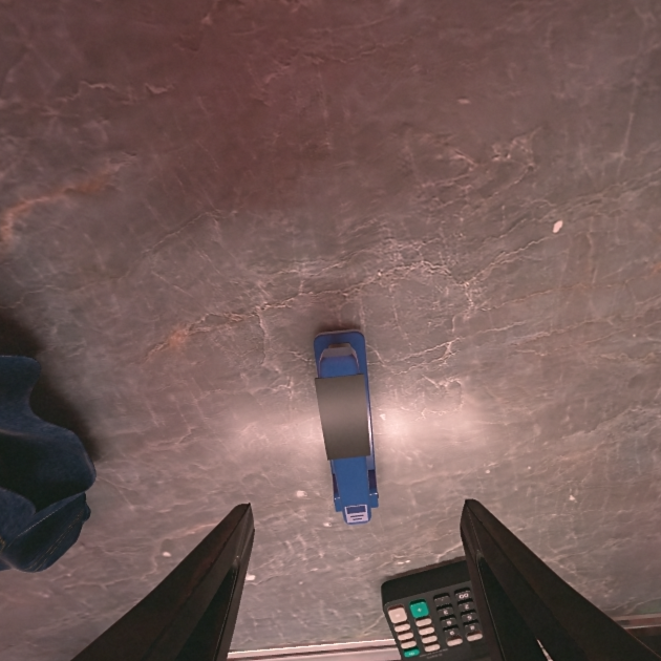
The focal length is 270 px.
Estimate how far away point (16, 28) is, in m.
0.140
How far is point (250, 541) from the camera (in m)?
0.090
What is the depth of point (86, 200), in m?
0.164
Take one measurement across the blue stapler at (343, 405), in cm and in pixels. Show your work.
Real span ~ 14.8 cm
Edge pixels: (337, 330), (353, 524)
Span in the image = sqrt((353 - 337)**2 + (524 - 330)**2) = 195 px
